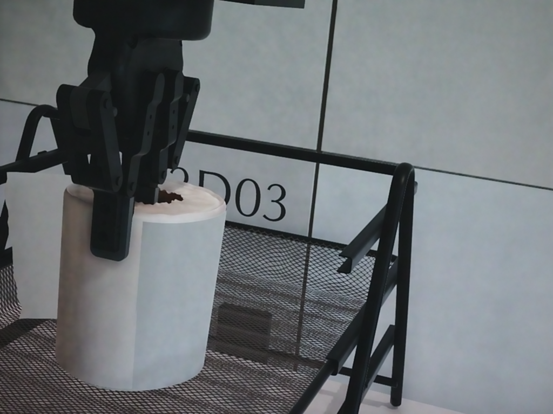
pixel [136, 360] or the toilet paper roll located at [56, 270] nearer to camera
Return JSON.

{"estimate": "pixel [136, 360]"}

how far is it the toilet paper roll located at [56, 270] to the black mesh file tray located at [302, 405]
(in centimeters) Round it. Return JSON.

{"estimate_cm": 21}

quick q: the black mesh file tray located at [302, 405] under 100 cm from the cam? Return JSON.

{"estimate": true}

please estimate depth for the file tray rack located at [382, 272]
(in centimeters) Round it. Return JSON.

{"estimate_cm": 59}

